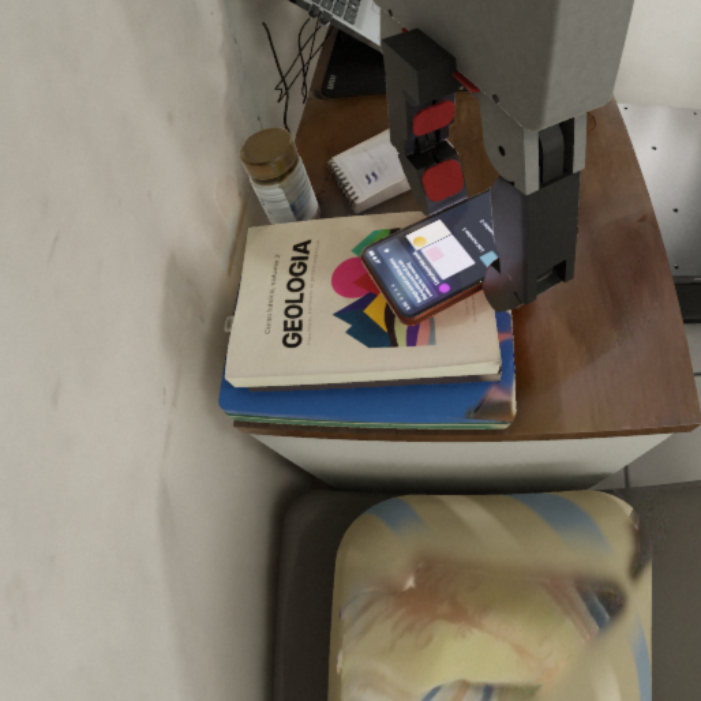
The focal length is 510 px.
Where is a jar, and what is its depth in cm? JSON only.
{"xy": [287, 195], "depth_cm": 49.2}
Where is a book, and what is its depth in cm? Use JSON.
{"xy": [463, 427], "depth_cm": 42.7}
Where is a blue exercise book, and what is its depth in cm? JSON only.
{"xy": [408, 408], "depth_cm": 41.9}
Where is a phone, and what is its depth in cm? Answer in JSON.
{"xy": [445, 262], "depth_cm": 39.0}
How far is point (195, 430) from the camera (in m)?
0.478
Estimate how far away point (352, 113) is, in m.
0.658
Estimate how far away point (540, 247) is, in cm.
28.6
